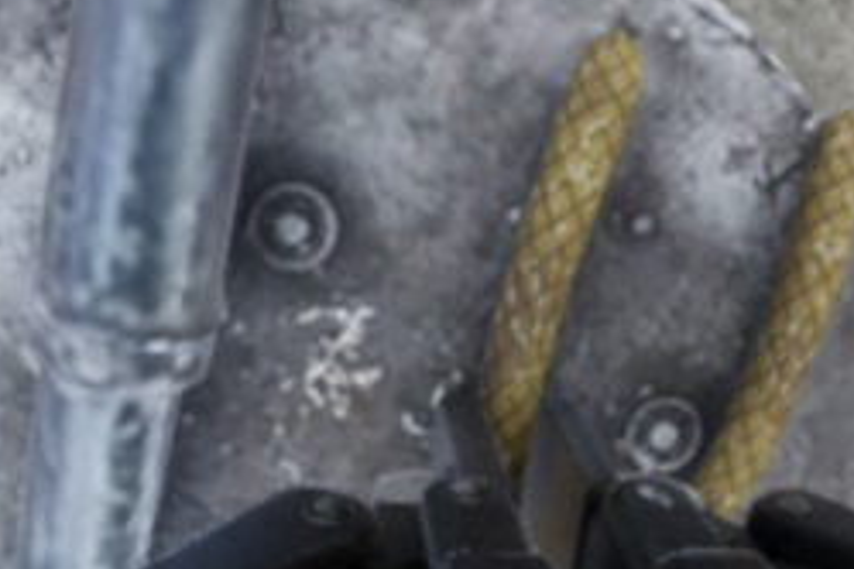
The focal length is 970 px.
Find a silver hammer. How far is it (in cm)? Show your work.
Position in the image: (118, 358)
Opposite edges: (41, 216), (229, 246)
Apparent size = √((229 − 41)² + (246 − 216)²) = 190 px
Physical size ≈ 2.8 cm
Depth = focal length × physical size ÷ apparent size = 970 × 2.8 ÷ 190 = 14.3 cm
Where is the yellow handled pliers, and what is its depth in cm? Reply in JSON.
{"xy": [567, 183], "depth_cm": 14.1}
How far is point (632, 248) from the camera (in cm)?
16.2
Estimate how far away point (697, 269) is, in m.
0.162
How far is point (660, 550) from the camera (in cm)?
10.6
